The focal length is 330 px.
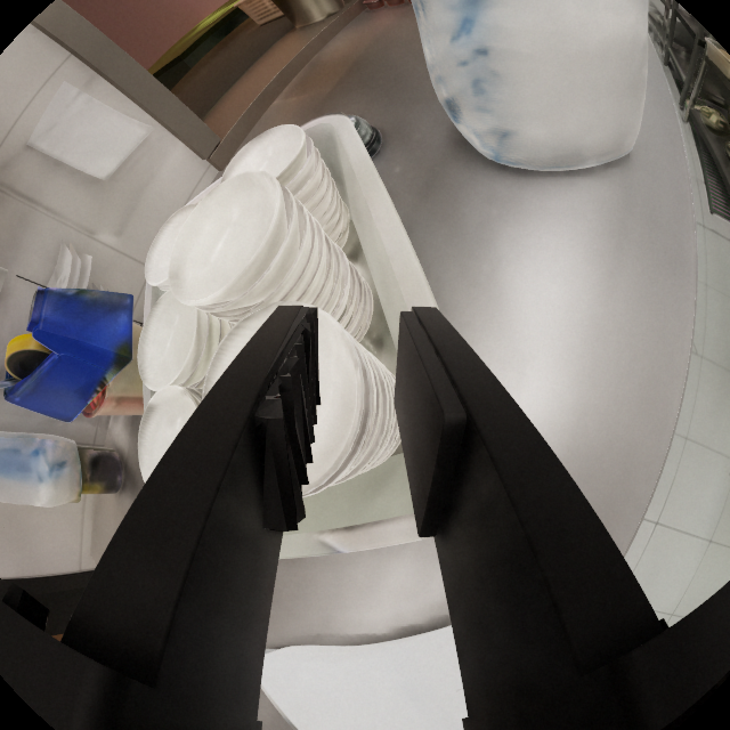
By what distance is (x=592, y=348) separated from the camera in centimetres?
20.7

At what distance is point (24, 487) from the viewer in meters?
0.225

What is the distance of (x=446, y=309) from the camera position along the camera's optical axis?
0.842 feet

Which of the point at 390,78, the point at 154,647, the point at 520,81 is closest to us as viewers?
the point at 154,647

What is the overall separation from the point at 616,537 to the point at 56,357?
1.627ft

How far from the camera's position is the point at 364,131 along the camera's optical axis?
301 mm

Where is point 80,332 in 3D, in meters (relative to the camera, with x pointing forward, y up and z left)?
(0.214, 0.029, 0.251)

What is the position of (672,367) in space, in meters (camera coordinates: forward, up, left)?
(0.177, -0.002, -0.237)

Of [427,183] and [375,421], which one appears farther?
[427,183]

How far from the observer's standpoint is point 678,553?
2.062 feet

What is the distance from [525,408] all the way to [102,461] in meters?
0.519

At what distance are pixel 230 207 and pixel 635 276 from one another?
29.9 cm

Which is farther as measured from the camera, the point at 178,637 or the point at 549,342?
the point at 549,342

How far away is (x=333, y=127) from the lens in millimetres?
215

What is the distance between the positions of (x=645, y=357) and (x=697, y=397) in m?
1.080

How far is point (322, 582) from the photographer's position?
245 millimetres

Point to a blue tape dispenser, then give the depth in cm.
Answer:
(73,367), 23.5 cm

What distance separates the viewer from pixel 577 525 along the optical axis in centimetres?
2.3
